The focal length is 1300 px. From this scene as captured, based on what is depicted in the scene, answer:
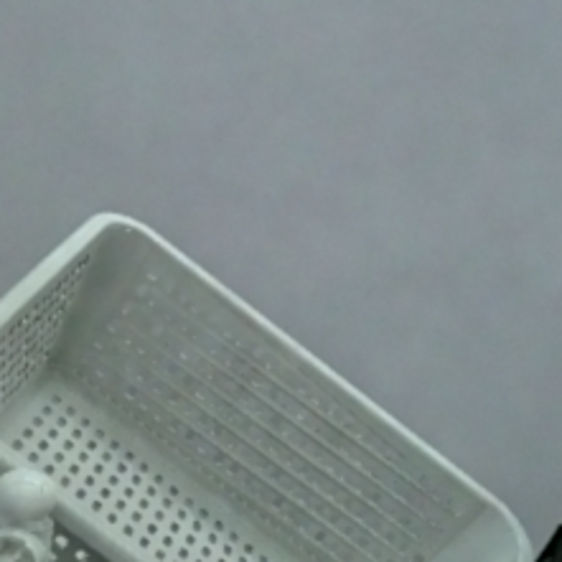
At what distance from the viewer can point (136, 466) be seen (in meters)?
0.810

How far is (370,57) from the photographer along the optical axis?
0.915 m

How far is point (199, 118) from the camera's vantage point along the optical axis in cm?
91.5

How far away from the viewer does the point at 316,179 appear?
0.920 metres

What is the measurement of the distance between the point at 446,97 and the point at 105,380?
12.30 inches

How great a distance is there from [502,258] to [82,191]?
302 mm

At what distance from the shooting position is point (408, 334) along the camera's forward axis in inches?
36.56

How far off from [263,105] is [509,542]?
34.3 centimetres

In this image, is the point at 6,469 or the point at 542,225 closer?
the point at 6,469

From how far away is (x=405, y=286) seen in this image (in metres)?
0.926

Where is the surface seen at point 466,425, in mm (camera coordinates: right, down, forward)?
(134, 104, 934)

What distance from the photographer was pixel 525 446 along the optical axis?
0.936 meters

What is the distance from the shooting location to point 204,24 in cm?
91.1

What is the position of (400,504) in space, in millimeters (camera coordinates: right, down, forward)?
(76, 143, 829)

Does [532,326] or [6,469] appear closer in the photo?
[6,469]

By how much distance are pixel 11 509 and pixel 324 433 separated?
331 mm

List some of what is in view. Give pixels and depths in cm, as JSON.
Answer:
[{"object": "white plastic basket", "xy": [26, 357], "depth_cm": 75.2}]
